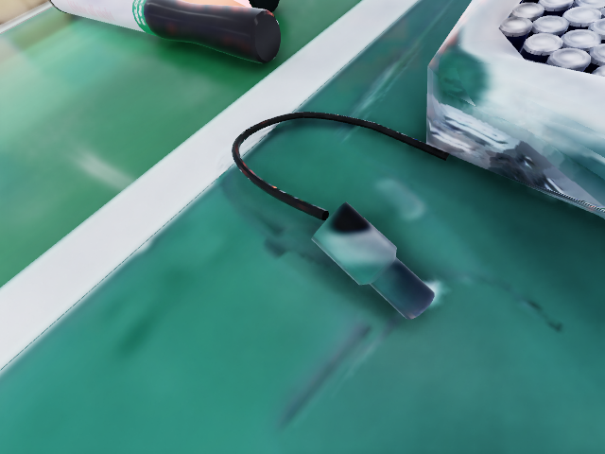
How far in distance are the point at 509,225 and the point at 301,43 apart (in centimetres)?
18.6

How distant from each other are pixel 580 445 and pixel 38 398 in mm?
178

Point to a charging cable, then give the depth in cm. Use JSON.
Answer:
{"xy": [386, 270], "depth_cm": 7.8}

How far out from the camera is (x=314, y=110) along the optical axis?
0.508 ft

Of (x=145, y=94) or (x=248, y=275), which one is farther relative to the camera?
(x=145, y=94)

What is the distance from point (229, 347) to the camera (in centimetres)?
9.8

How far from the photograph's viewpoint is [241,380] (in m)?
0.092

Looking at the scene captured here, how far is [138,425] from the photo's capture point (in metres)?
0.090

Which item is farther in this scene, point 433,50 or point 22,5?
point 22,5

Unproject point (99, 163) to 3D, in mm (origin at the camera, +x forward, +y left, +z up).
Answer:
(167, 129, 41)

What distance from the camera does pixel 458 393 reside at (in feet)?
0.262

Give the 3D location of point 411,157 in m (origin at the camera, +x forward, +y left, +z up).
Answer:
(0.126, -0.053, 0.033)

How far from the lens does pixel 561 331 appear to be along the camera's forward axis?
8.3 cm

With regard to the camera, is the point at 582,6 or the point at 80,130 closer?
the point at 582,6

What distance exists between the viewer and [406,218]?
0.364ft

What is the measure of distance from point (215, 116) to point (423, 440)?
18.7 cm

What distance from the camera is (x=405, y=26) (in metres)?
0.182
